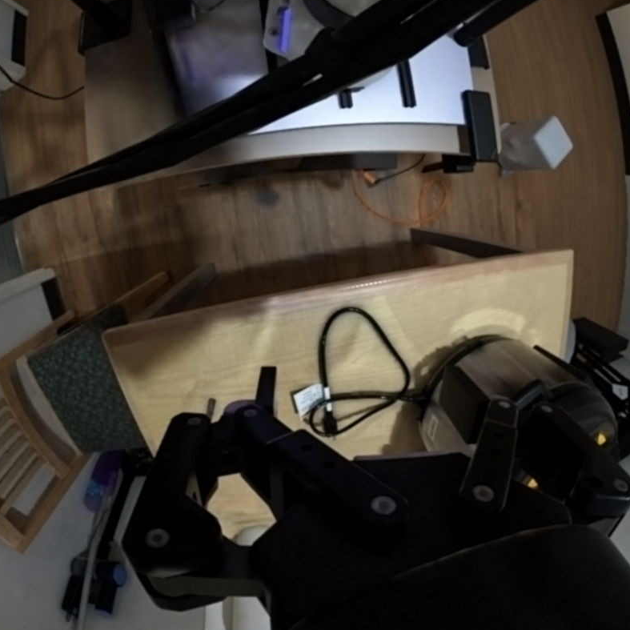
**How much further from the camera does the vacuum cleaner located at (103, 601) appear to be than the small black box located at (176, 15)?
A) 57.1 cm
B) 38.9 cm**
B)

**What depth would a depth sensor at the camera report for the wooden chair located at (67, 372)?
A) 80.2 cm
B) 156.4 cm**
A)

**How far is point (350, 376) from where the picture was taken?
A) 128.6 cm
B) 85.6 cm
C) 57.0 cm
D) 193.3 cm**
C)

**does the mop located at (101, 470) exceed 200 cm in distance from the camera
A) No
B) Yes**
A)

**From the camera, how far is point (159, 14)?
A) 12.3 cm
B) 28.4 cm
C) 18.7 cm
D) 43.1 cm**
B)

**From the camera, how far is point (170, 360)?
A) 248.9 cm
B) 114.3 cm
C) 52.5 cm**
C)

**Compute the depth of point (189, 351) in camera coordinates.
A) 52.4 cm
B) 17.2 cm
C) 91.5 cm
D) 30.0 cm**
A)

